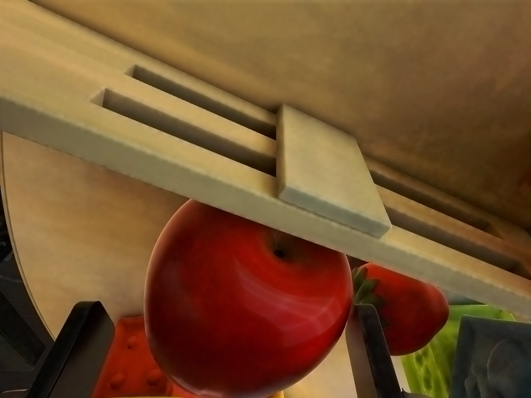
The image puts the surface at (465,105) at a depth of 10.8 cm.
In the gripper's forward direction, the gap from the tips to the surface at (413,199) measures 2.1 cm.
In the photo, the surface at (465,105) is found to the right of the gripper.
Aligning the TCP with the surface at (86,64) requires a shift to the left.
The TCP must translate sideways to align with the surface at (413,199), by 7.1 cm to the right.
